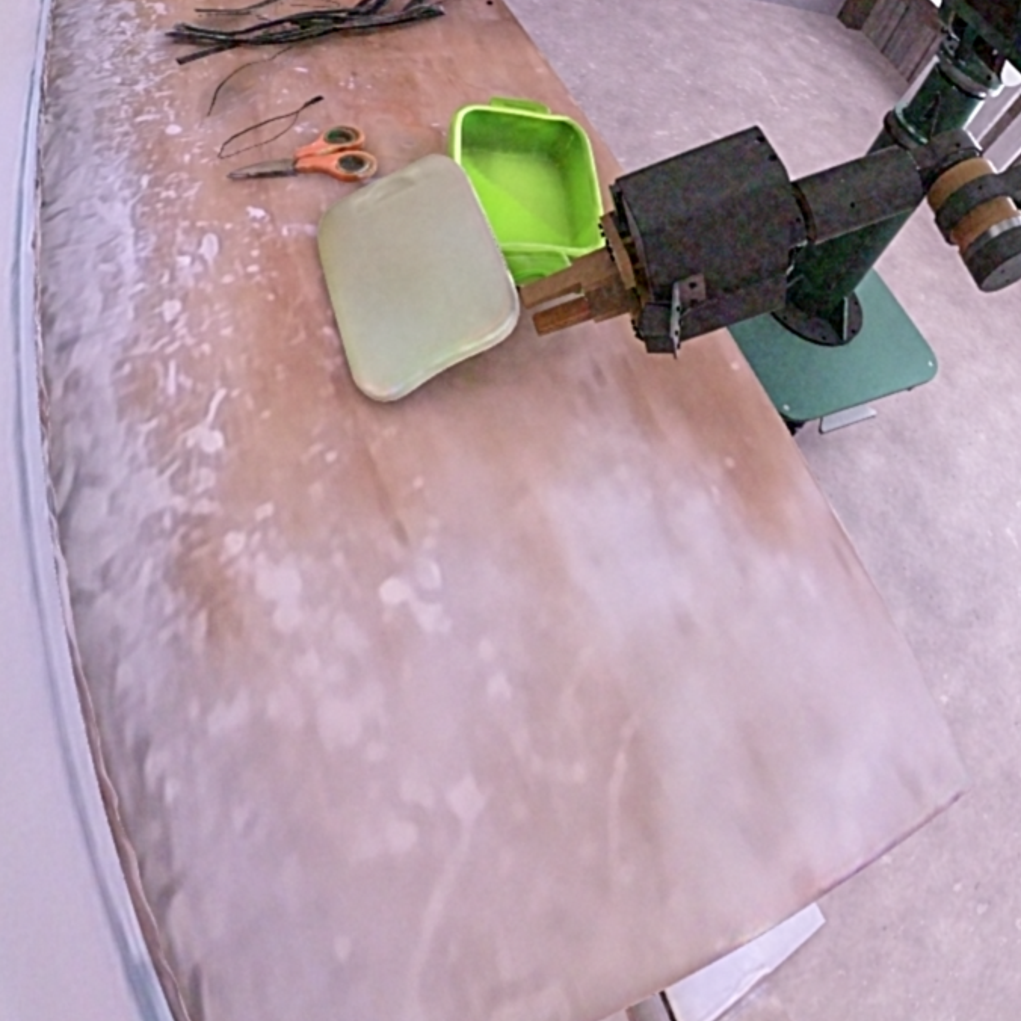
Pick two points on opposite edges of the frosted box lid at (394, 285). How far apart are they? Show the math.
Physical size: about 11.6 cm
Edge pixels: (335, 315), (494, 235)
Apparent size = sqrt((494 - 335)^2 + (315 - 235)^2) = 178 px
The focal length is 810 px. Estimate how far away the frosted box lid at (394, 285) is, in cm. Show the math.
Depth = focal length * physical size / apparent size = 810 * 11.6 / 178 = 52.8 cm
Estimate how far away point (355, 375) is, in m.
0.494
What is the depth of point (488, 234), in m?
0.515
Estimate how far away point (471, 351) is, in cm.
48.5
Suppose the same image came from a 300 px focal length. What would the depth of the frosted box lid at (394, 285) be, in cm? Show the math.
Depth = focal length * physical size / apparent size = 300 * 11.6 / 178 = 19.6 cm
